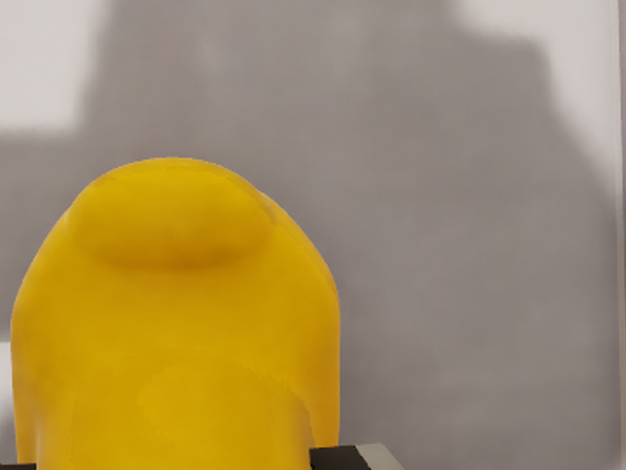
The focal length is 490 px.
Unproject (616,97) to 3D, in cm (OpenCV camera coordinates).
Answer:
(8.9, -4.4, 17.3)

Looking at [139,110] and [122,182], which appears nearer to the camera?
[122,182]

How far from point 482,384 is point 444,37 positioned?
0.340 ft

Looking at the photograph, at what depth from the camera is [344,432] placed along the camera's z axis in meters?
0.15

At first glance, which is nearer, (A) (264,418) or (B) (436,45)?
(A) (264,418)

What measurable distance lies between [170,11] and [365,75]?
6.0 centimetres

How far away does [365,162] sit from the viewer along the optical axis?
150 mm

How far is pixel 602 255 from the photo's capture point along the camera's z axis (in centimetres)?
17.6

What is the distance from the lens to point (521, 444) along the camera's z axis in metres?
0.17

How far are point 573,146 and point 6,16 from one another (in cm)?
17.2

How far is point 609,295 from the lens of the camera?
0.581 ft

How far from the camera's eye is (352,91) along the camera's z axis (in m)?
0.15

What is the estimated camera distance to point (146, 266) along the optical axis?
0.08m

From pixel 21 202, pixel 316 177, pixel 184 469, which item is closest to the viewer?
pixel 184 469

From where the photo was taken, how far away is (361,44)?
147 millimetres

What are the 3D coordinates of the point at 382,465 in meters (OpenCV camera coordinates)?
(0.009, 0.034, 0.082)

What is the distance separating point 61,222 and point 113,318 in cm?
2.1

